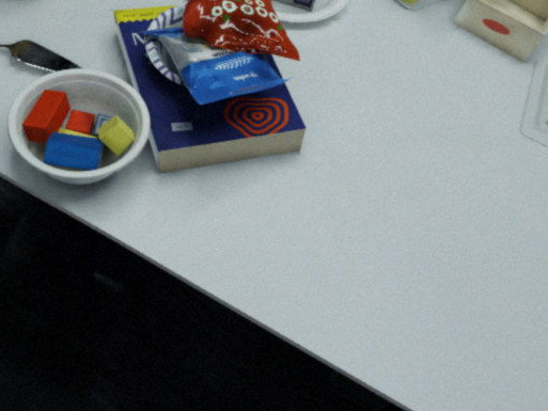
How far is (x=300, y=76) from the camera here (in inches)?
35.67

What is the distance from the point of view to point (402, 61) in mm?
970

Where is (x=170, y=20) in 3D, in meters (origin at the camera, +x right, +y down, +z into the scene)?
(-0.133, -0.238, 0.800)

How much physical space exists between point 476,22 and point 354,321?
561 mm

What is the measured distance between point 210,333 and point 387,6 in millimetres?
838

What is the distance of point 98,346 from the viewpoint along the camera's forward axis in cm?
142.5

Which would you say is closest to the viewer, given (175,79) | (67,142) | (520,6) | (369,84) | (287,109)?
(67,142)

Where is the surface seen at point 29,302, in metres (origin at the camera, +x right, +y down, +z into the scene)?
(-0.545, 0.214, 1.434)

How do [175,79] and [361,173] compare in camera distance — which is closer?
[175,79]

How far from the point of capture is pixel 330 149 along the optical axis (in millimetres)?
849

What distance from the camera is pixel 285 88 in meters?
0.821

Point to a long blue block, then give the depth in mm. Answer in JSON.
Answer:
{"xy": [76, 151], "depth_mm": 693}

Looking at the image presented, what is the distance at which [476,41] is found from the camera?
3.395ft

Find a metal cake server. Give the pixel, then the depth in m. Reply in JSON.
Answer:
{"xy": [21, 47], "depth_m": 0.799}

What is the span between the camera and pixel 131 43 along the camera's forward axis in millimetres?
805

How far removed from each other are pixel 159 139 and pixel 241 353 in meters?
0.863

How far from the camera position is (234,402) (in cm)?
143.7

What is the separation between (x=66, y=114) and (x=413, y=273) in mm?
450

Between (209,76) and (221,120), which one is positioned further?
(221,120)
